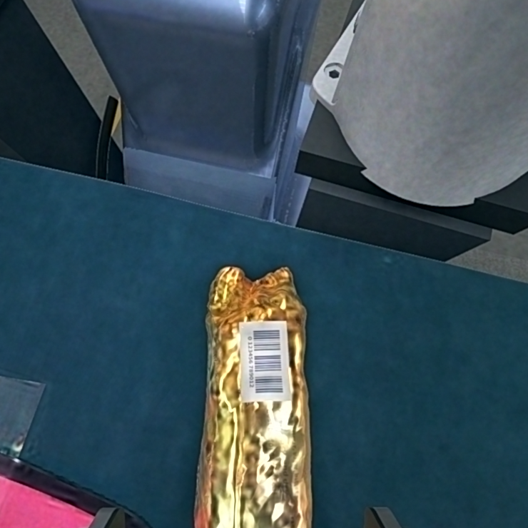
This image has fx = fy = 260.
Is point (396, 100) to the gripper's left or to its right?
Right.

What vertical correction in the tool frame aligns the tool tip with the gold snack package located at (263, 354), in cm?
4.9 cm up.

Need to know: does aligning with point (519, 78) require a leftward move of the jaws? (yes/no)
no

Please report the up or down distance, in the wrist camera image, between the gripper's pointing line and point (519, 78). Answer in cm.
17.5 cm up in the tool frame.

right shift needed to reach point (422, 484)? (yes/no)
yes

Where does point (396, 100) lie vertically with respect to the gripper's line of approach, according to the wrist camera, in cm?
Around 18.8 cm up, I think.

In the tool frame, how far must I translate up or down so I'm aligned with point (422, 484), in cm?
It's 3.7 cm down.

